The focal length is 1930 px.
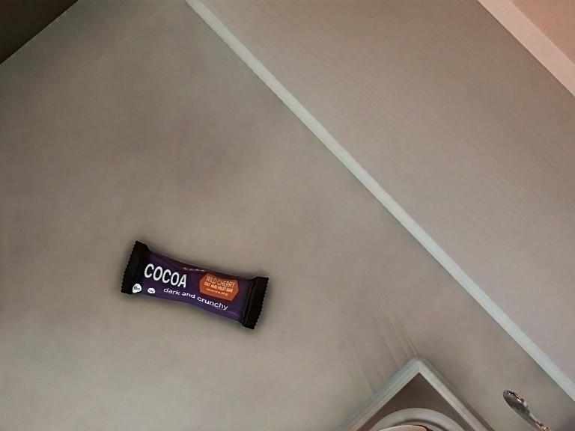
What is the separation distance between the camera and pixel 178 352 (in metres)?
1.955

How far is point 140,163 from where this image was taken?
2008 millimetres

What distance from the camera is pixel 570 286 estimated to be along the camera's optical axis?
1.474 metres

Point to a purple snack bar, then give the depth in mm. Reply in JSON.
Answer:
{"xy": [140, 277], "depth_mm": 1961}

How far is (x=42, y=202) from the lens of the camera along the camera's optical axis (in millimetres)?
1988

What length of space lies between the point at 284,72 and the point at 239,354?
20.71 inches

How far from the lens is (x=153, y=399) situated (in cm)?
194.0

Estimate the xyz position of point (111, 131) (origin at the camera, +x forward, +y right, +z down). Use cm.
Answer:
(201.5, -18.3, -8.8)

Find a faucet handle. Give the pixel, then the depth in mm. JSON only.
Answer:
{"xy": [518, 403], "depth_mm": 1867}

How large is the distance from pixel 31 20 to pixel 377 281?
0.447 metres

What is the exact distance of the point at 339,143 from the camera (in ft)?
4.883

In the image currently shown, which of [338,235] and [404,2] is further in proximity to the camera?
[338,235]

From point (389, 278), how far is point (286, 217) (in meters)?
0.124

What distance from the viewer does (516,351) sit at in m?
1.984

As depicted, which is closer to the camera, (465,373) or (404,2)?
(404,2)

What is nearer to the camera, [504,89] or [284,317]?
[504,89]

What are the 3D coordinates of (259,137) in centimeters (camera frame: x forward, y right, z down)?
(202.6, -2.9, -8.2)

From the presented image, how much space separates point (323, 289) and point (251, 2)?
53.4 centimetres

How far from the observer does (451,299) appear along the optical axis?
1.994 metres
